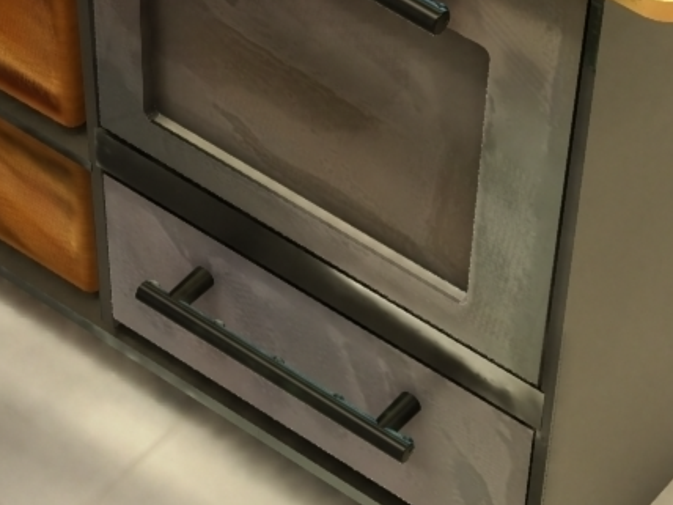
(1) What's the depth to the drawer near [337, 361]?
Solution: About 1.54m.
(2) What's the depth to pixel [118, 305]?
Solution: About 1.67m.
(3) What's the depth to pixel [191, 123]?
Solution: About 1.51m.
